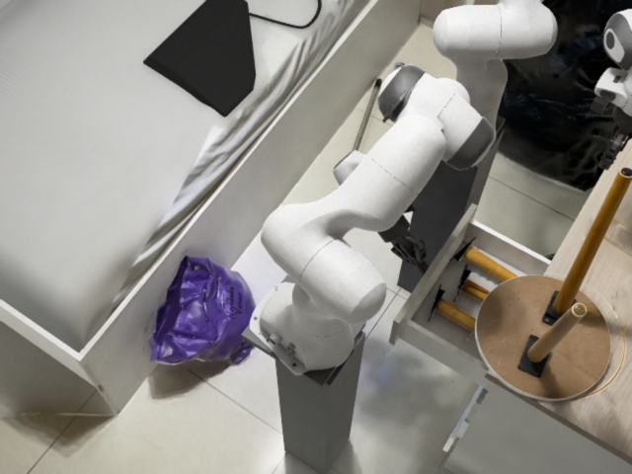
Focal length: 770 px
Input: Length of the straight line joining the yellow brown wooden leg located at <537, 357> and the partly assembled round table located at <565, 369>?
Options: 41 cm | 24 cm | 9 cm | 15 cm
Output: 9 cm
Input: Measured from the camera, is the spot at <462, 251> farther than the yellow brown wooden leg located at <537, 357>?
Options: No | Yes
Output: Yes
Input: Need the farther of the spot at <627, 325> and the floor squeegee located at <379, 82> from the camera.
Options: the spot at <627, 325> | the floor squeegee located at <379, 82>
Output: the floor squeegee located at <379, 82>
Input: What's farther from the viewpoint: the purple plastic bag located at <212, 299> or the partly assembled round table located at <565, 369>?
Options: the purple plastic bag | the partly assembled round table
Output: the purple plastic bag
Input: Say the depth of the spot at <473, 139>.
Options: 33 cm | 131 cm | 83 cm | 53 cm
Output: 131 cm
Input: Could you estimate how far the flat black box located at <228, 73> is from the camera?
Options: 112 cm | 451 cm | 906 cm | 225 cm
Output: 225 cm
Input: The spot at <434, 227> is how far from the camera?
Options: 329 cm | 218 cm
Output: 218 cm
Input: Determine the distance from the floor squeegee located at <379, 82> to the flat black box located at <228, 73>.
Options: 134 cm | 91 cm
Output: 91 cm
